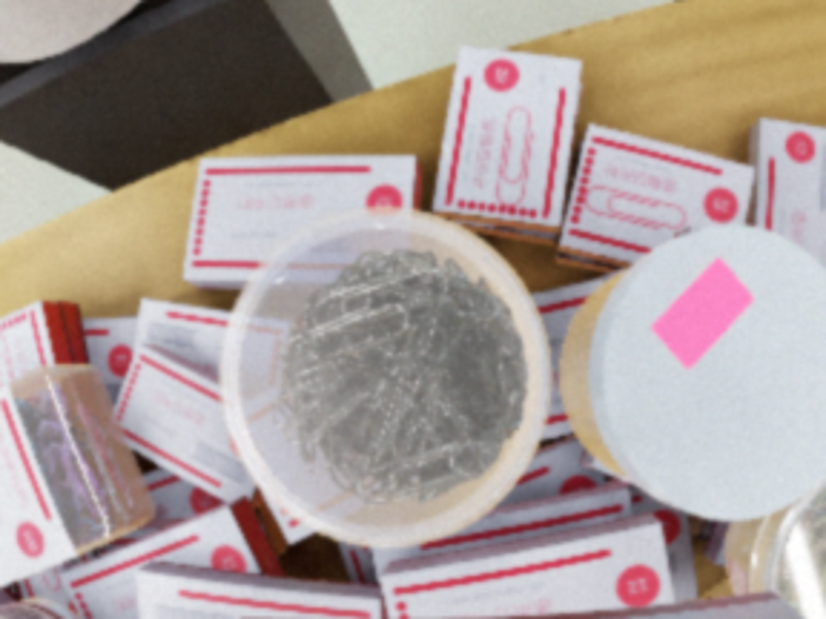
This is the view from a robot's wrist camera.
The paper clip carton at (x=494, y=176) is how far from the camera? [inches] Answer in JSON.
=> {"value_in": 9}
